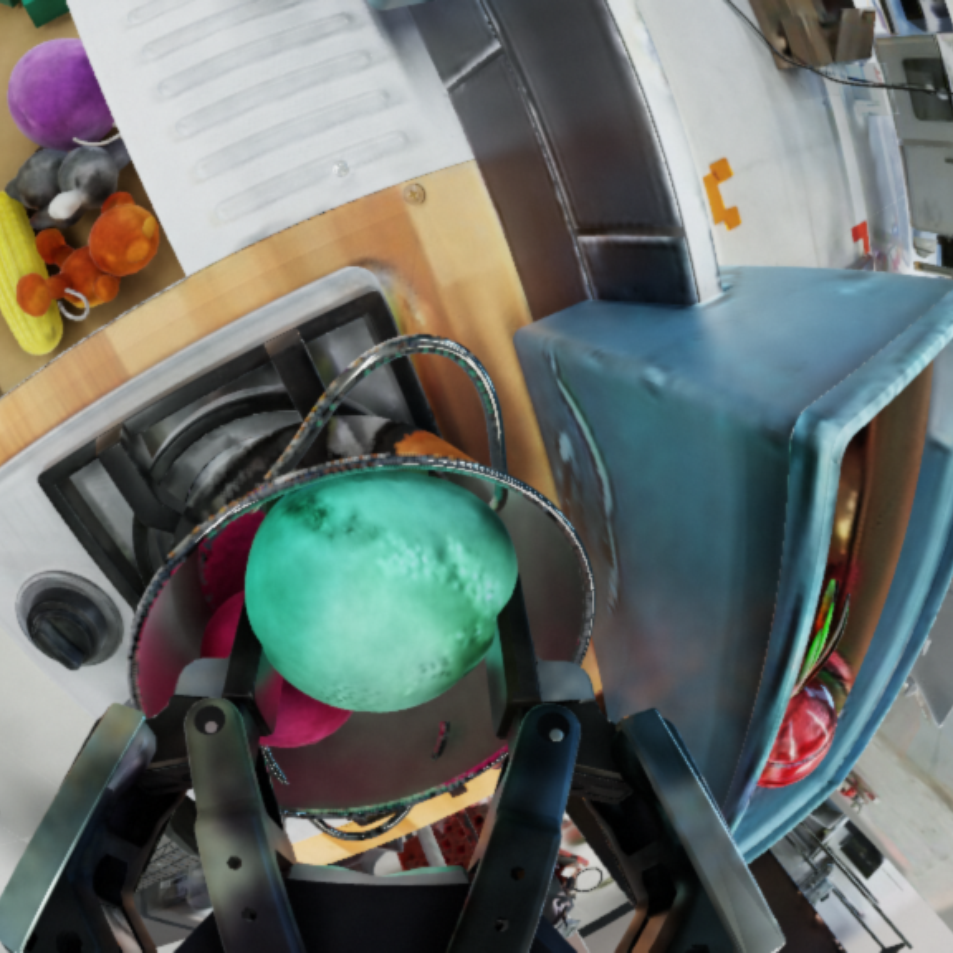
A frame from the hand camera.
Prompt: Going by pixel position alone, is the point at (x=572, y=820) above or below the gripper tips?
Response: Below

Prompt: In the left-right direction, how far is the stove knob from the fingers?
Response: 12.8 cm left

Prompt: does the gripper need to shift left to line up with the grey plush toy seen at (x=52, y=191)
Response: Yes

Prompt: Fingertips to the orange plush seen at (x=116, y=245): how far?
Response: 18.8 cm

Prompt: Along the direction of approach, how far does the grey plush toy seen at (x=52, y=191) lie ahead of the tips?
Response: 14.1 cm

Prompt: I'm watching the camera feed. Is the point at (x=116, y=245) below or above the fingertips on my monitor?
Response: Above

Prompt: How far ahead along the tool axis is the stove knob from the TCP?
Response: 0.8 cm

